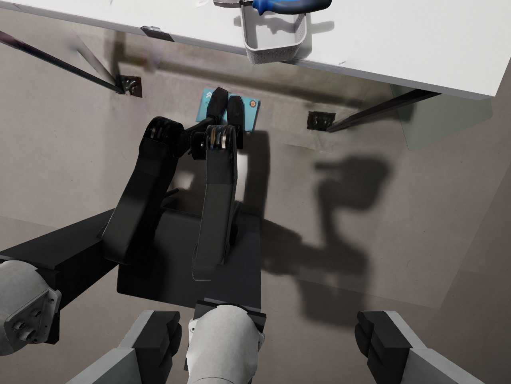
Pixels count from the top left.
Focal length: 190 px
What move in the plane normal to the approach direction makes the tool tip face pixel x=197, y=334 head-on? left 13.2 cm, down 32.7 cm
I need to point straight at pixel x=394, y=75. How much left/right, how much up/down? right 22.3 cm, up 18.3 cm
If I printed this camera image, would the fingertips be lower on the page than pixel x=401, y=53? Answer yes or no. yes
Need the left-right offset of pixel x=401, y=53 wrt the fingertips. right 22.9 cm
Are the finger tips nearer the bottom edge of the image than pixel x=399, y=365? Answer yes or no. no
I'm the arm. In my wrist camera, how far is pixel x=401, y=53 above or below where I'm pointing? up 21.5 cm
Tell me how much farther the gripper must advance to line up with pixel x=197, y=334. 25.8 cm
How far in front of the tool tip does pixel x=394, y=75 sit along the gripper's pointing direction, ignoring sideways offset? 28.5 cm
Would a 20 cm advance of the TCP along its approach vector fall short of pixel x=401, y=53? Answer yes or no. yes
